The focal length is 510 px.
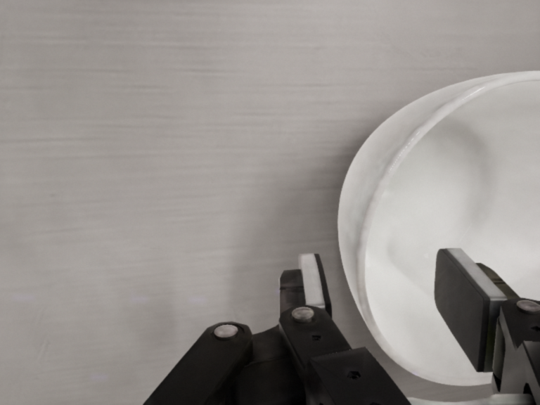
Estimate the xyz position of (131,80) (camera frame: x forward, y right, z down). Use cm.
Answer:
(21.8, -5.9, -5.2)

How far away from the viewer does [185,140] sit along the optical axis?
232 mm

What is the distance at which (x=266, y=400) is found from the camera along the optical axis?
4.66 inches

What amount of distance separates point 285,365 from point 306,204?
145 millimetres

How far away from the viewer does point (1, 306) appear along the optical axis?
234 millimetres

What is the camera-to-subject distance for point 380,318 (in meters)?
0.22

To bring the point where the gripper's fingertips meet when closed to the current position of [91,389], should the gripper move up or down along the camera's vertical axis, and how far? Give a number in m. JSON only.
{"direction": "down", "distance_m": 0.070}

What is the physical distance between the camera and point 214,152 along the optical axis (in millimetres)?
237

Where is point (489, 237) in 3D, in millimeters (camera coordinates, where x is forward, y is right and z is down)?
(270, 116, 18)

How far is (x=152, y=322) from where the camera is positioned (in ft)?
0.84

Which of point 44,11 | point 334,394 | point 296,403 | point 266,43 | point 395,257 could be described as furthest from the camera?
point 395,257

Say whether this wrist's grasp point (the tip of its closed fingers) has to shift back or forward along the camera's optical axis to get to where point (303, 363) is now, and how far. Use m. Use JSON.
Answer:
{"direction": "back", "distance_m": 0.065}

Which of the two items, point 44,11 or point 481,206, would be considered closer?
point 44,11

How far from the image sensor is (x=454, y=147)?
26.2 centimetres

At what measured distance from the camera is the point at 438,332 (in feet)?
0.79

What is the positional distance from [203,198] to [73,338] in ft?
0.30

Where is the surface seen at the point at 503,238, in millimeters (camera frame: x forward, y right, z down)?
(265, 121, 19)

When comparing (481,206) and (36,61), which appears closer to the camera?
(36,61)

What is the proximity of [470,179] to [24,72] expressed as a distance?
0.717 feet

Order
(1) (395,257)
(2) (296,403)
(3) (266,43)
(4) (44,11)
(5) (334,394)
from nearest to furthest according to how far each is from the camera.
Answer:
(5) (334,394) < (2) (296,403) < (4) (44,11) < (3) (266,43) < (1) (395,257)

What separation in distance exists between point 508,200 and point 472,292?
0.15m

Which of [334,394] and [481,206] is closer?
[334,394]

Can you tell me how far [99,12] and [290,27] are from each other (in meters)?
0.08

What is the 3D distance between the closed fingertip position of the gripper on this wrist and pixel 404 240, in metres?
0.11

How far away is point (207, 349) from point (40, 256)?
15.0cm

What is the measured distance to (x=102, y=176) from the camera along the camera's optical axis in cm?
22.8

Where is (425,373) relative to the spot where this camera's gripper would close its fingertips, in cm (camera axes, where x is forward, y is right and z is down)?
(3.9, 2.8, 4.6)
